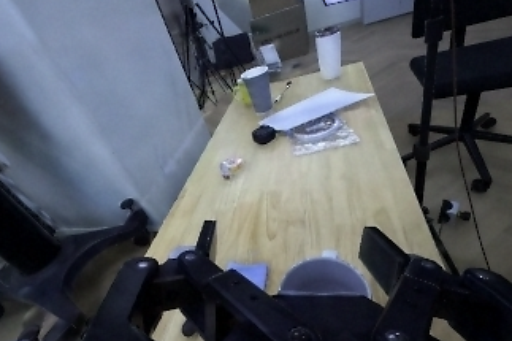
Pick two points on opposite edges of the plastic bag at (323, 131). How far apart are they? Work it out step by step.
Real size: about 14.8 cm
Edge pixels: (289, 139), (346, 126)
Apparent size = sqrt((346 - 289)^2 + (139 - 126)^2) = 58 px
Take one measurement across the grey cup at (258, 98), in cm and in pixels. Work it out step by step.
Real size: about 15.8 cm
Edge pixels: (253, 68), (261, 115)
Apparent size = sqrt((261 - 253)^2 + (115 - 68)^2) = 48 px
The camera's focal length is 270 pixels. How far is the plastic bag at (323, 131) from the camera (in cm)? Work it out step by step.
Distance = focal length * real size / apparent size = 270 * 14.8 / 58 = 68.9 cm
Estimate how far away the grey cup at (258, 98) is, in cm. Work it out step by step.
Distance = focal length * real size / apparent size = 270 * 15.8 / 48 = 88.9 cm
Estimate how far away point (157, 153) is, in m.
1.695
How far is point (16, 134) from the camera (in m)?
1.420
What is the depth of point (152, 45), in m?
1.741
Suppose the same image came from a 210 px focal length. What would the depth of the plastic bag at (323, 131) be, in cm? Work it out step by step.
Distance = focal length * real size / apparent size = 210 * 14.8 / 58 = 53.6 cm
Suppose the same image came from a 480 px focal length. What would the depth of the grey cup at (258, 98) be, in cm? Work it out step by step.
Distance = focal length * real size / apparent size = 480 * 15.8 / 48 = 158.0 cm
